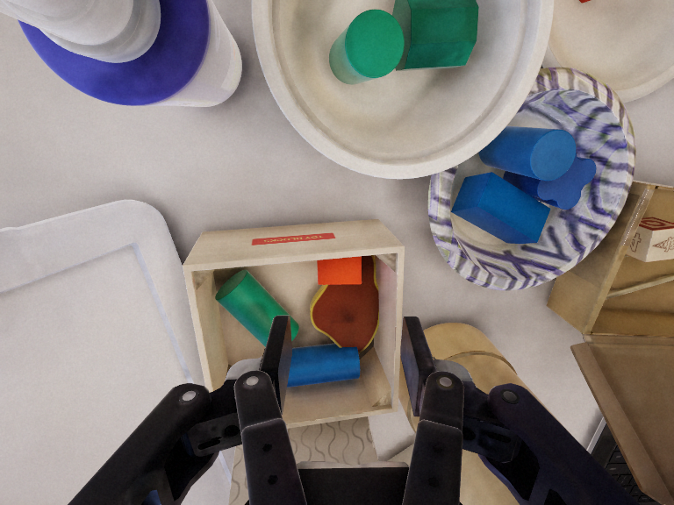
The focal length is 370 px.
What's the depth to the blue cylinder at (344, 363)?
Approx. 287 mm
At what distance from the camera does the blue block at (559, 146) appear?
Approx. 216 mm
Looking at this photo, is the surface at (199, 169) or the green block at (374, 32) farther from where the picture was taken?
The surface at (199, 169)
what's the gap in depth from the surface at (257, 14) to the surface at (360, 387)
Approx. 119 mm
